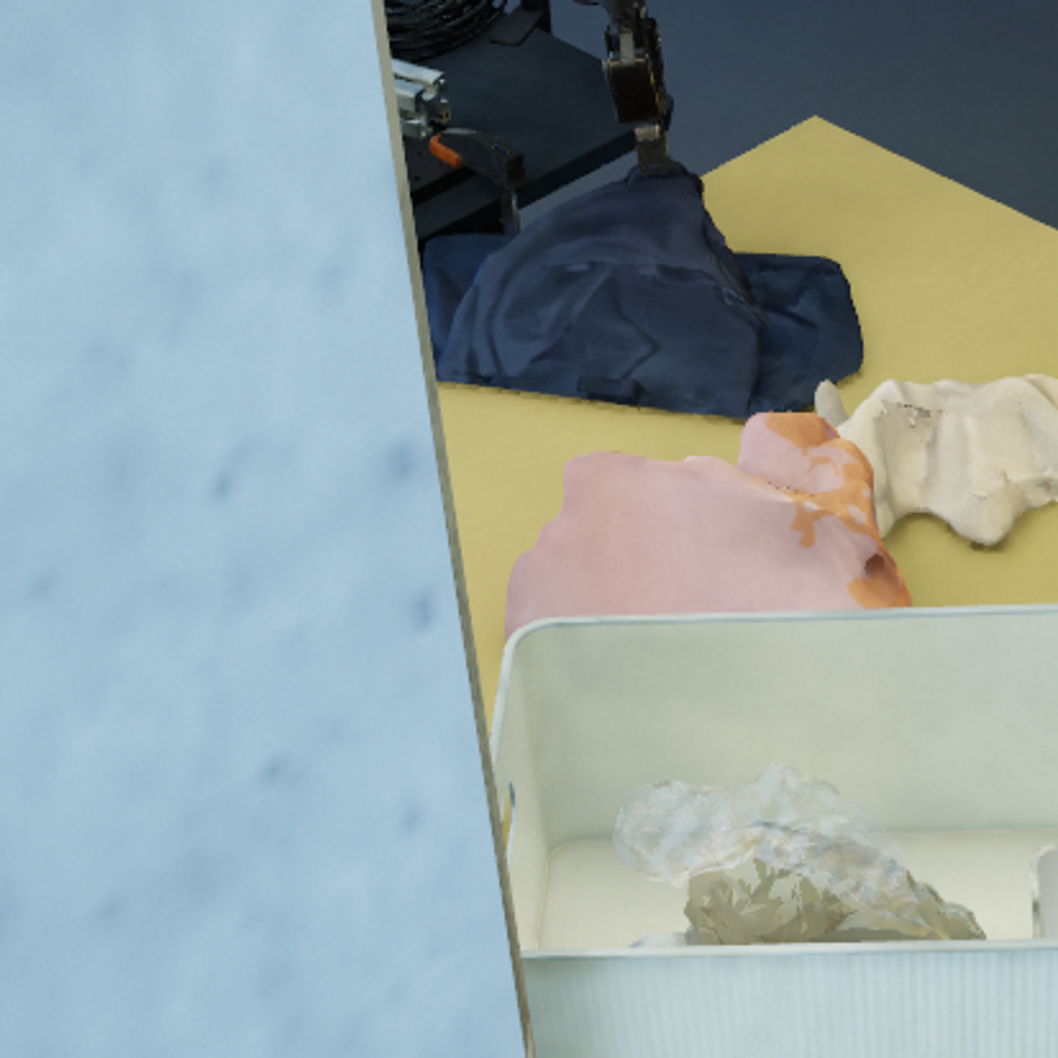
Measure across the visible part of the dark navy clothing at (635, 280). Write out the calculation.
Real size ≈ 32.5 cm
Opposite edges: (422, 256), (855, 306)
Size in pixels = √((855 − 422)² + (306 − 256)²) = 436 px
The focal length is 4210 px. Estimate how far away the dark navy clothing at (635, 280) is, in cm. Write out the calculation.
Distance from the camera = focal length × real size ÷ size in pixels = 4210 × 32.5 ÷ 436 = 313.8 cm
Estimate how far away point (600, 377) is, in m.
2.879
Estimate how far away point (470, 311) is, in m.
2.928
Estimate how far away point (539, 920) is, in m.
2.442
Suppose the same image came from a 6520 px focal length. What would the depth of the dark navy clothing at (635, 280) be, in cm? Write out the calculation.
Distance from the camera = focal length × real size ÷ size in pixels = 6520 × 32.5 ÷ 436 = 486.0 cm
